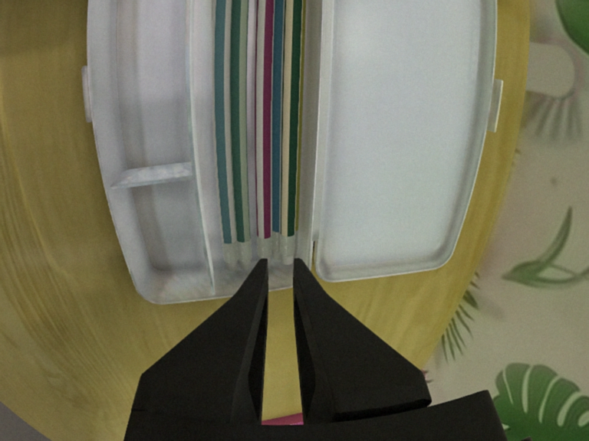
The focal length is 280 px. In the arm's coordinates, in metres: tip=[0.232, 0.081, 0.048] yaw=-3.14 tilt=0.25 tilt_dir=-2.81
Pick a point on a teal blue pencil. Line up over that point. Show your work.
Teal blue pencil: pixel (226, 198)
Where the gripper would land: (268, 236)
Error right in the picture ~ -0.019 m
Error up in the picture ~ 0.023 m
Picture right, in the arm's axes = (cos(yaw), sin(yaw)) = (cos(-3.14), sin(-3.14)) = (-1.000, -0.002)
Picture up, in the arm's axes = (-sin(yaw), cos(yaw)) = (0.002, -1.000)
Move = error right * picture right + error up * picture up = -0.019 * (-1.000, -0.002) + 0.023 * (0.002, -1.000) = (0.019, -0.023) m
New position = tip + move = (0.232, 0.081) + (0.019, -0.023) = (0.251, 0.058) m
Length of the move = sqrt(0.019**2 + (-0.023)**2) = 0.030 m
Lined up before moving (within 0.02 m)? 0.030 >= 0.02, so no
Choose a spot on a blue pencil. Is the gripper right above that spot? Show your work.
Blue pencil: pixel (277, 204)
Where the gripper would land: (268, 236)
Error right in the picture ~ 0.005 m
Error up in the picture ~ 0.017 m
Picture right, in the arm's axes = (cos(yaw), sin(yaw)) = (cos(-3.14), sin(-3.14)) = (-1.000, -0.002)
Picture up, in the arm's axes = (-sin(yaw), cos(yaw)) = (0.002, -1.000)
Move = error right * picture right + error up * picture up = 0.005 * (-1.000, -0.002) + 0.017 * (0.002, -1.000) = (-0.005, -0.017) m
New position = tip + move = (0.232, 0.081) + (-0.005, -0.017) = (0.227, 0.064) m
Length of the move = sqrt((-0.005)**2 + (-0.017)**2) = 0.018 m
Lined up (within 0.02 m)? 0.018 < 0.02, so yes
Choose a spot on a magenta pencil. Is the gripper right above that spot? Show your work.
Magenta pencil: pixel (261, 213)
Where the gripper would land: (268, 236)
Error right in the picture ~ -0.003 m
Error up in the picture ~ 0.013 m
Picture right, in the arm's axes = (cos(yaw), sin(yaw)) = (cos(-3.14), sin(-3.14)) = (-1.000, -0.002)
Picture up, in the arm's axes = (-sin(yaw), cos(yaw)) = (0.002, -1.000)
Move = error right * picture right + error up * picture up = -0.003 * (-1.000, -0.002) + 0.013 * (0.002, -1.000) = (0.003, -0.013) m
New position = tip + move = (0.232, 0.081) + (0.003, -0.013) = (0.235, 0.068) m
Length of the move = sqrt(0.003**2 + (-0.013)**2) = 0.013 m
Lined up (within 0.02 m)? 0.013 < 0.02, so yes
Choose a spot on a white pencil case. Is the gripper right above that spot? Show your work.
White pencil case: pixel (403, 189)
Where the gripper would land: (268, 236)
Error right in the picture ~ 0.068 m
Error up in the picture ~ 0.026 m
Picture right, in the arm's axes = (cos(yaw), sin(yaw)) = (cos(-3.14), sin(-3.14)) = (-1.000, -0.002)
Picture up, in the arm's axes = (-sin(yaw), cos(yaw)) = (0.002, -1.000)
Move = error right * picture right + error up * picture up = 0.068 * (-1.000, -0.002) + 0.026 * (0.002, -1.000) = (-0.068, -0.026) m
New position = tip + move = (0.232, 0.081) + (-0.068, -0.026) = (0.164, 0.055) m
Length of the move = sqrt((-0.068)**2 + (-0.026)**2) = 0.073 m
Lined up (within 0.02 m)? 0.073 >= 0.02, so no
